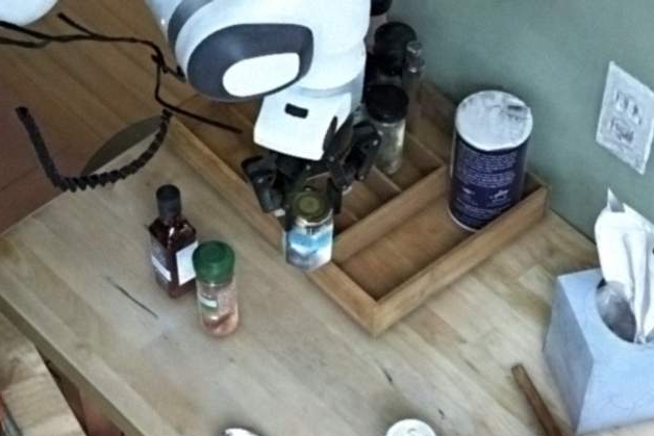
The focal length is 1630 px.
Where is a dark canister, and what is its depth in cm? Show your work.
Location: (493, 159)
Endpoints: (451, 158), (525, 165)
Size in the image = sqrt((525 - 451)**2 + (165 - 158)**2) = 74 px
True size ~ 8.1 cm
Depth = focal length * true size / size in the image = 1630 * 8.1 / 74 = 178.4 cm
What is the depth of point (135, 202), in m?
1.834
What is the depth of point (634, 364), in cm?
160.9
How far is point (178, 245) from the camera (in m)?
1.692
